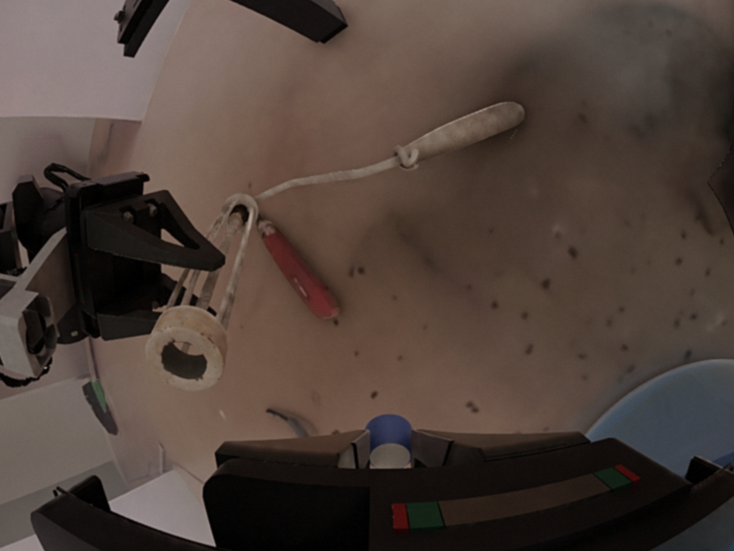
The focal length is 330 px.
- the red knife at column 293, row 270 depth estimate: 0.378 m.
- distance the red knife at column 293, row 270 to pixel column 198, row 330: 0.261 m.
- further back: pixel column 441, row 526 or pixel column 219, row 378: Pixel column 219, row 378.
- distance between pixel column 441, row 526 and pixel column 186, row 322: 0.121 m.
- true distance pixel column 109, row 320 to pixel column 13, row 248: 0.101 m.
